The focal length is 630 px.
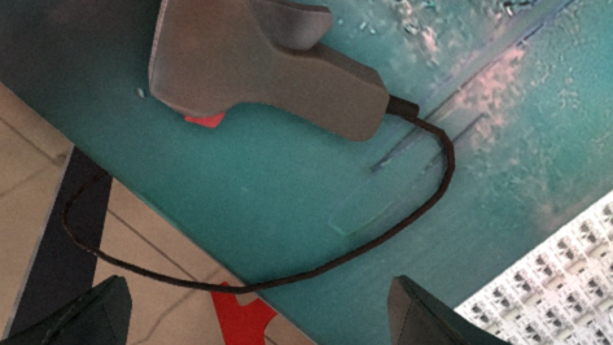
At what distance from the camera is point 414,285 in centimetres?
13.4

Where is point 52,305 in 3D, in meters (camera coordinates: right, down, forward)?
(-0.201, 0.105, 0.492)

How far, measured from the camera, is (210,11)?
28.1 centimetres

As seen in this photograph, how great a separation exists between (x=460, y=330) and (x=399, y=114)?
247mm

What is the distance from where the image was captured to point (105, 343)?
0.127 m

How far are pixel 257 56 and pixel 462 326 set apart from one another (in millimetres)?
214

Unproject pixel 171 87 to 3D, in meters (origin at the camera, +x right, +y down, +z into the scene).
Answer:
(-0.065, -0.041, 0.302)

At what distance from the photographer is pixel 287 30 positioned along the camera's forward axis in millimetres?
303

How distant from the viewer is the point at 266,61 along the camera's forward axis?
0.990 ft

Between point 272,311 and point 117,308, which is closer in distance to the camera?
point 117,308

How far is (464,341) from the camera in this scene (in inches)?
3.93

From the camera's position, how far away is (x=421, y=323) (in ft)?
0.390

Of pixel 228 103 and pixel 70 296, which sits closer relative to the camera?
pixel 228 103

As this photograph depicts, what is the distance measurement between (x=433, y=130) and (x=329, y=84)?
0.078m

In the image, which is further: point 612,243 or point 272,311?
point 272,311

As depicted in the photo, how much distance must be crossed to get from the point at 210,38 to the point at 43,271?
1.064 ft

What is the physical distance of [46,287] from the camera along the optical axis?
1.659ft
